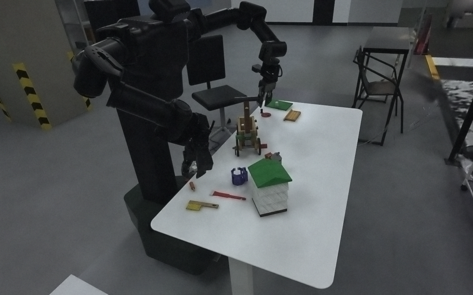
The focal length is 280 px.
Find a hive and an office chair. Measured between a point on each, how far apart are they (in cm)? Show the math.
Hive: pixel (264, 186), depth ~ 85.8 cm
Office chair: pixel (203, 56), depth ~ 277.5 cm
Gap across the image ~ 110.9 cm
Depth gap = 277.5 - 85.8 = 191.7 cm
Total distance = sqrt(gap across the image**2 + depth gap**2) = sqrt(110.9**2 + 191.7**2) = 221.5 cm
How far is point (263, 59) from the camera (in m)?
1.37
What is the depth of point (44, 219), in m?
2.09
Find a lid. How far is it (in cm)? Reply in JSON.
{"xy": [288, 105], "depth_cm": 169.5}
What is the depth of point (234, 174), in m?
1.06
